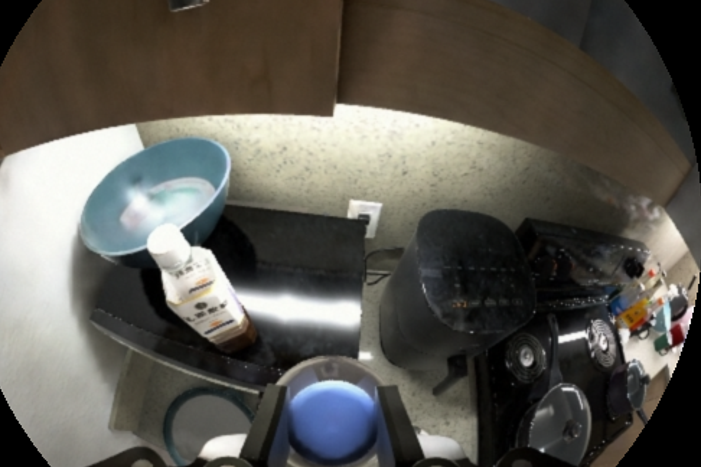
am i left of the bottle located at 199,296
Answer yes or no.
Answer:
No
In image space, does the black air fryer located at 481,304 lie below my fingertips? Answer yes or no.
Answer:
No
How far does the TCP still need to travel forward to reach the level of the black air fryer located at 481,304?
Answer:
283 millimetres
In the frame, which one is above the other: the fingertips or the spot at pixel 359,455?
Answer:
The fingertips
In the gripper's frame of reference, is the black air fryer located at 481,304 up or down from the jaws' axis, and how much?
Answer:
Down by 62 millimetres
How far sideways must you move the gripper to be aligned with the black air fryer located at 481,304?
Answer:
Right by 244 millimetres
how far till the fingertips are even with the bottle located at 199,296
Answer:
115 millimetres
